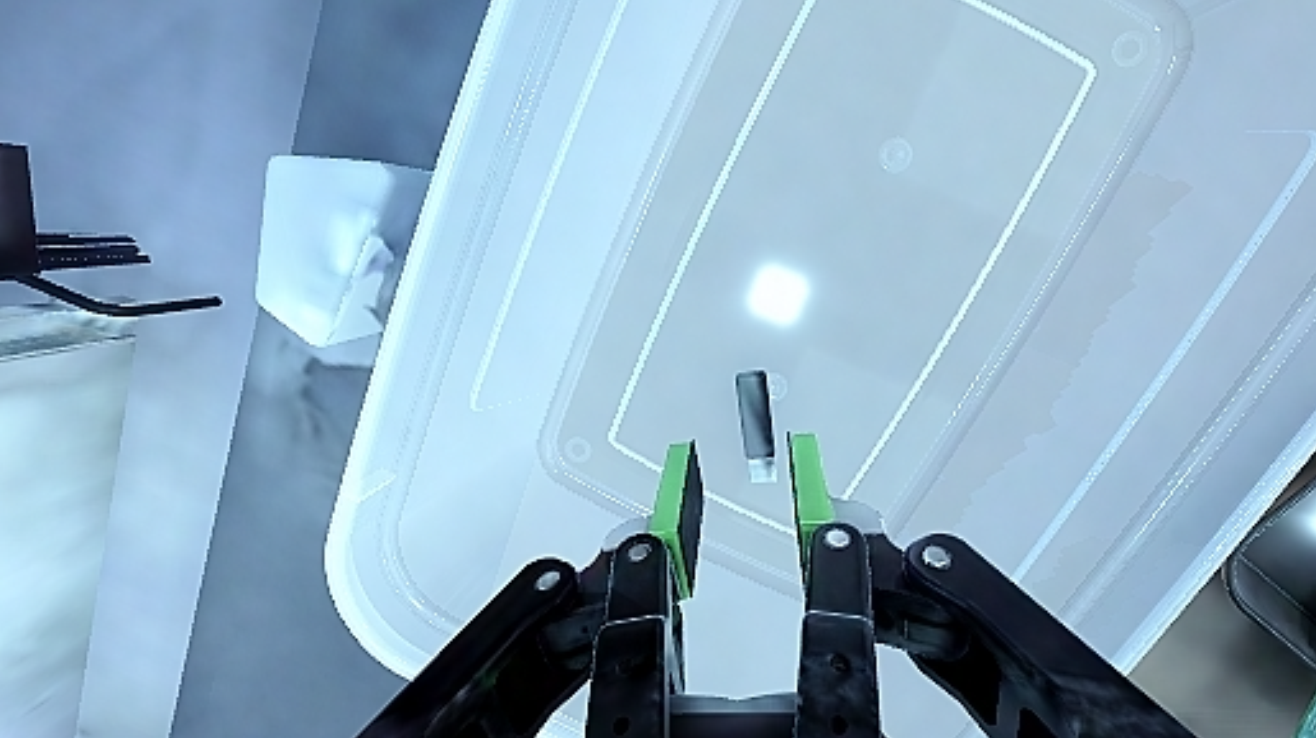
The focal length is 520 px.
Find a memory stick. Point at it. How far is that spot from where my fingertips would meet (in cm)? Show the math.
Where the fingertips would meet: at (745, 473), depth ≈ 15.7 cm
Memory stick: at (757, 437), depth ≈ 23.3 cm
Forward = object depth - fingertip depth = 23.3 - 15.7 = 7.6 cm
Right of the fingertips ≈ 1.0 cm
Down from the fingertips ≈ 0.6 cm
Distance = sqrt(forward^2 + right^2 + down^2) = sqrt(7.6^2 + 1.0^2 + 0.6^2) = 7.7 cm
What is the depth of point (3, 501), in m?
1.150
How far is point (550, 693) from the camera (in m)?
0.109
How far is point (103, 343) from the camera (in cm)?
121.3
